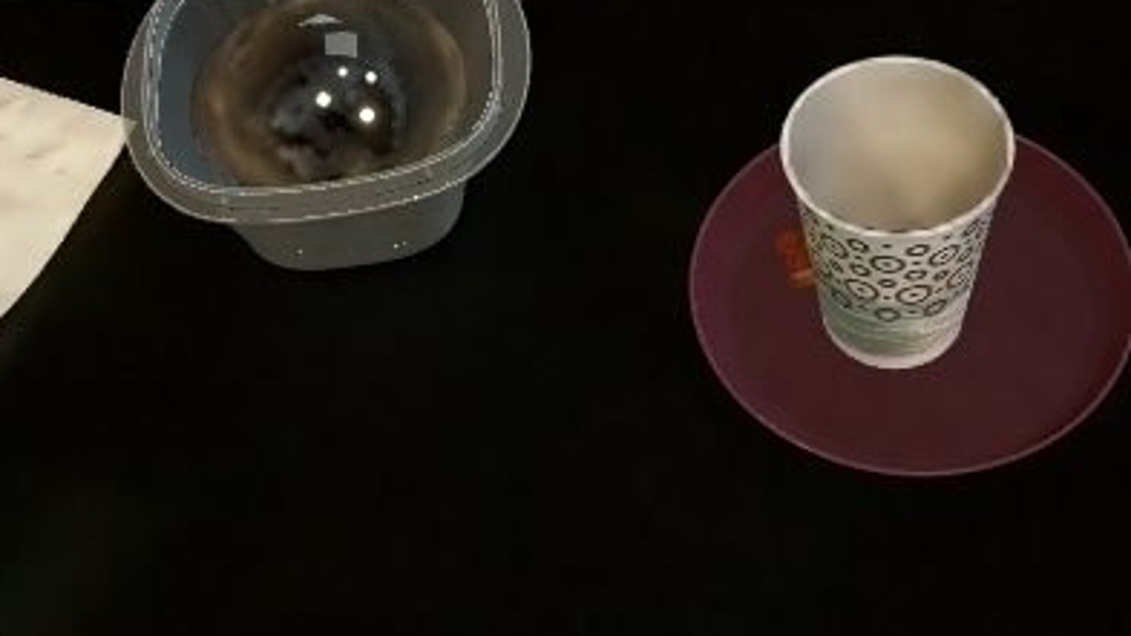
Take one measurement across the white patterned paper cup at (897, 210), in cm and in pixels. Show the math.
Real size ≈ 8.2 cm
Endpoints: (805, 234), (1007, 182)
Apparent size = √((1007 - 805)² + (234 - 182)²) = 209 px
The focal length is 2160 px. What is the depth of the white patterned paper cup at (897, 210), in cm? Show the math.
Depth = focal length · real size / apparent size = 2160 · 8.2 / 209 = 84.7 cm
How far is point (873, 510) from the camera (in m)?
0.86
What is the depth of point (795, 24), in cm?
103.0
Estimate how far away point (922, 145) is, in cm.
88.4
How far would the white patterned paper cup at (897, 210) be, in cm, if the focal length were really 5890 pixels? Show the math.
Depth = focal length · real size / apparent size = 5890 · 8.2 / 209 = 231.1 cm
